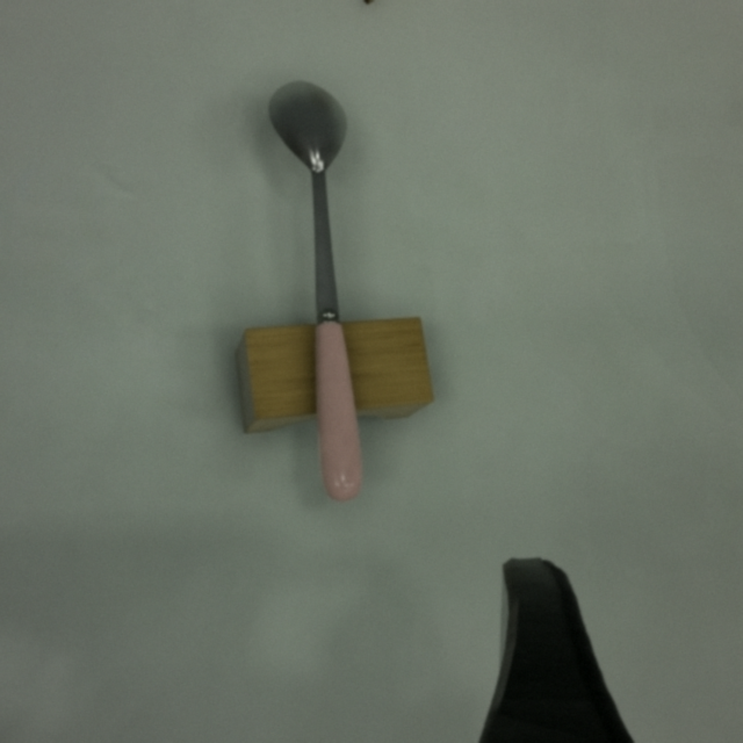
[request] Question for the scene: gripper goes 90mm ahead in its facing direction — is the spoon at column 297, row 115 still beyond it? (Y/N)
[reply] Y.
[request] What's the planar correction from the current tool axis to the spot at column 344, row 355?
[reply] 50mm to the left, 20mm down.
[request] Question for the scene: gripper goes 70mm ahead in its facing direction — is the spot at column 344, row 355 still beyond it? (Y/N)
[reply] Y.
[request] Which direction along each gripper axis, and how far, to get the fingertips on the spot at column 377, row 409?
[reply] 40mm to the left, 40mm down, 168mm forward.
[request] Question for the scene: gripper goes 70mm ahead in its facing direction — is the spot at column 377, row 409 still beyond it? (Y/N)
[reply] Y.
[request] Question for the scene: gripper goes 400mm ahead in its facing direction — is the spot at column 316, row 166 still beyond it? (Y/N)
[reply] N.
